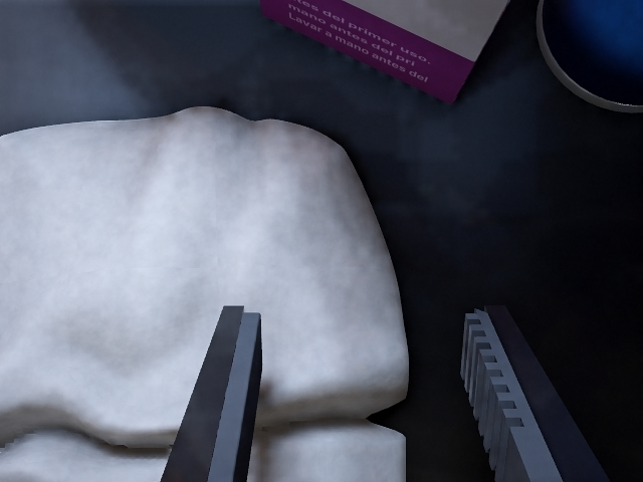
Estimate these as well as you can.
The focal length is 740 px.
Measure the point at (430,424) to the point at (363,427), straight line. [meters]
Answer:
Estimated: 0.015m.
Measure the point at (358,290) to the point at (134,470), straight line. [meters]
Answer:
Estimated: 0.056m.
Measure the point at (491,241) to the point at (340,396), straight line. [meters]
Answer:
Estimated: 0.053m.
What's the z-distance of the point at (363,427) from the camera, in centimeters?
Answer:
Around 15.8cm.
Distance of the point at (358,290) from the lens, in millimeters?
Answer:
Its depth is about 156mm.
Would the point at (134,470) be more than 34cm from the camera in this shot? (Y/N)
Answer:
N
